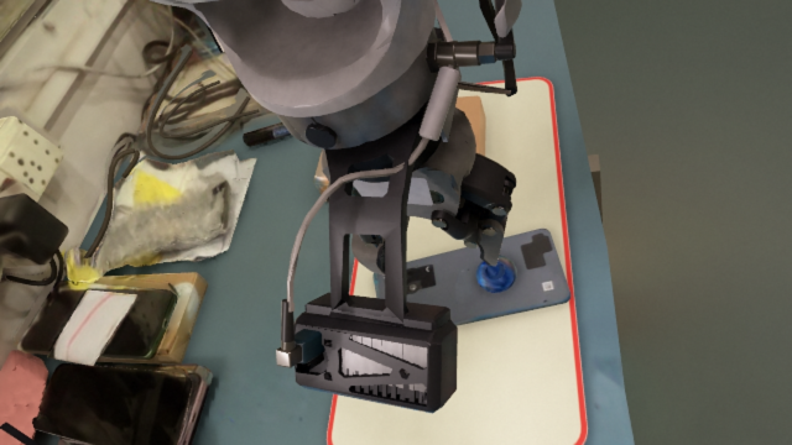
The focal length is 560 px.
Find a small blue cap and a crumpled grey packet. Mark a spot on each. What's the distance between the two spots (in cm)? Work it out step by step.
Small blue cap: at (493, 275), depth ≈ 49.9 cm
Crumpled grey packet: at (154, 220), depth ≈ 68.6 cm
Gap across the image ≈ 38.4 cm
Depth gap = 68.6 − 49.9 = 18.7 cm
Distance = √(gap across the image² + depth gap²) = √(38.4² + 18.7²) = 42.7 cm
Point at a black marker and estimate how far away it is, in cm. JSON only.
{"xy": [269, 135], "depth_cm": 72.1}
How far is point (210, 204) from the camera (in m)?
0.658
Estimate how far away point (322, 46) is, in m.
0.209
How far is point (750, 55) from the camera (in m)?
1.549
